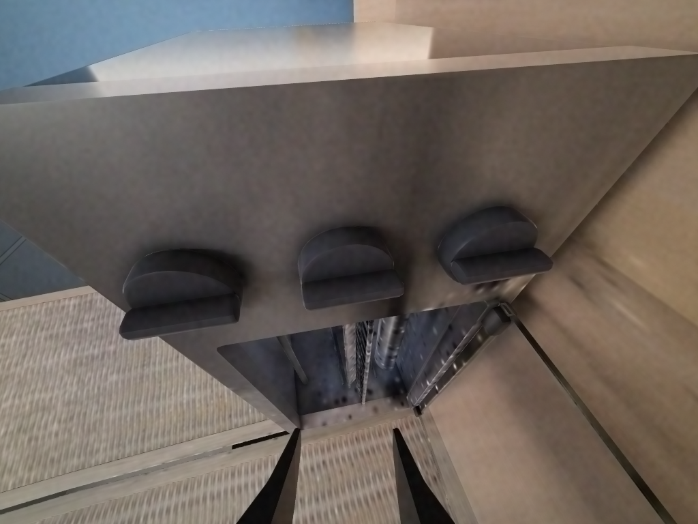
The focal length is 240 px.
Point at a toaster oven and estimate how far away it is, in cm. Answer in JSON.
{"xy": [368, 245], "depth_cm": 7.8}
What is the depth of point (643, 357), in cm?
10.7
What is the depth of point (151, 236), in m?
0.07
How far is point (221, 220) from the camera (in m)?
0.07
